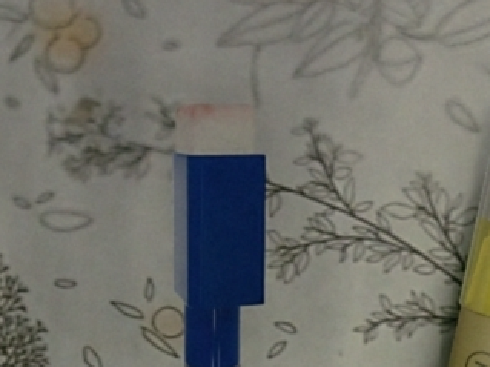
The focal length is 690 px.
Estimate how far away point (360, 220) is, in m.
0.148
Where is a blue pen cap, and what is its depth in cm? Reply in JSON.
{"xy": [218, 251], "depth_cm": 10.0}
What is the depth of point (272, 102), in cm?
14.6
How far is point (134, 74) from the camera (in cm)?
14.7
